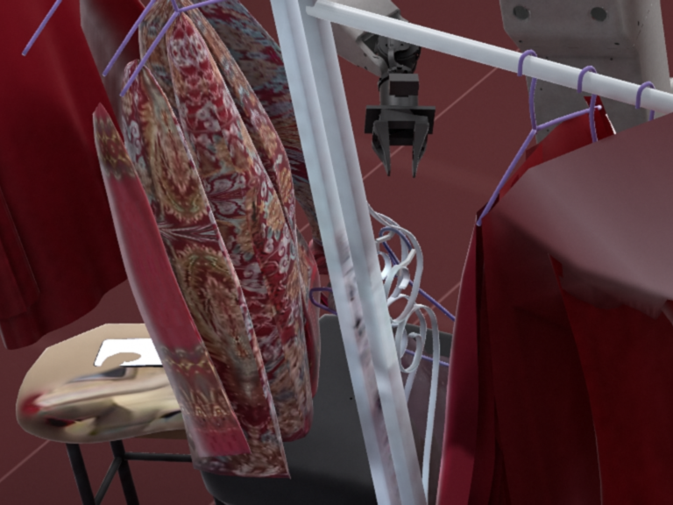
Does the camera see the red patterned garment located at [210, 236] from a shorter distance than the beige cushion located at [59, 383]? yes
how far away is the surface at [571, 303] from the camera in this shot
Answer in centimetres. Reply in plain English. Looks like 347 cm.
What distance separates the beige cushion located at [59, 383] from the stool located at [87, 493] (centimetres)? Reply in plain English. Somewhere around 23 cm.
